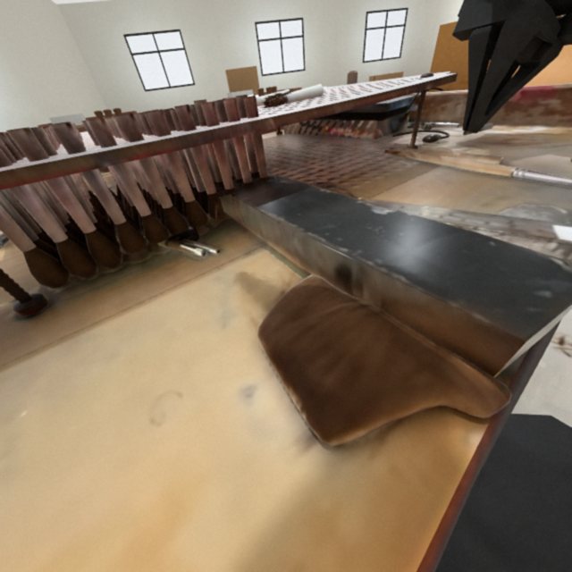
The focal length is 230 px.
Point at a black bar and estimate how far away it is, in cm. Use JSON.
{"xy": [483, 288], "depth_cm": 6.7}
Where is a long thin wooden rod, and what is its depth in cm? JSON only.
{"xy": [466, 163], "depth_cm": 19.6}
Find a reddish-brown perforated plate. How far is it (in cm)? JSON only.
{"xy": [188, 170], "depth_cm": 16.0}
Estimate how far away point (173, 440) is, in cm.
6.4
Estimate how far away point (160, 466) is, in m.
0.06
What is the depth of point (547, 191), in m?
0.15
